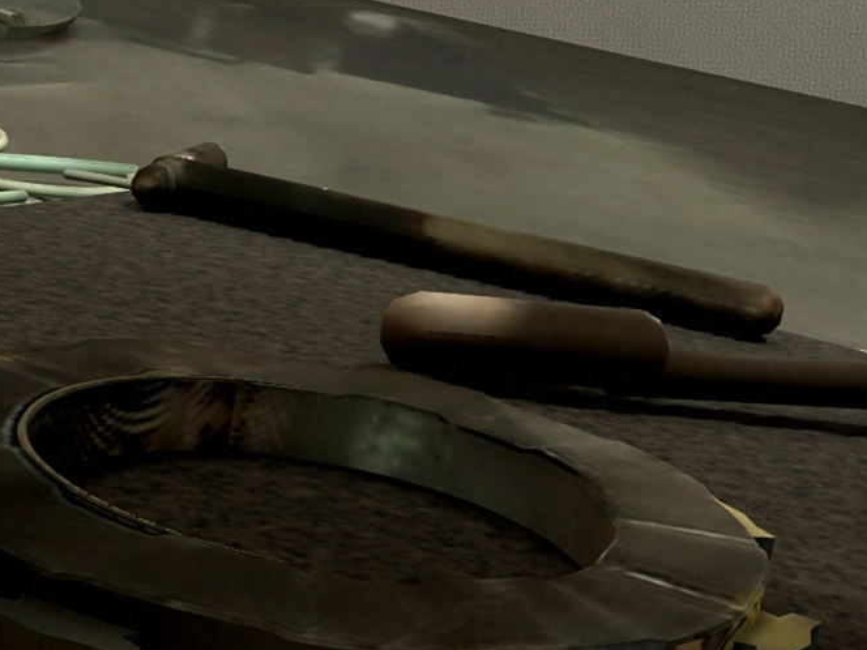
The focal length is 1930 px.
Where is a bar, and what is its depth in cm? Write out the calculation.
Pixel: (193, 184)
Edges: (145, 166), (783, 302)
Apparent size = sqrt((783 - 145)^2 + (302 - 166)^2) = 652 px
Actual size ≈ 14.9 cm
Depth = focal length * actual size / apparent size = 1930 * 14.9 / 652 = 44.1 cm
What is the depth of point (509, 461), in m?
0.27
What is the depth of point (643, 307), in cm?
43.3
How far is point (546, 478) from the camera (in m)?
0.26
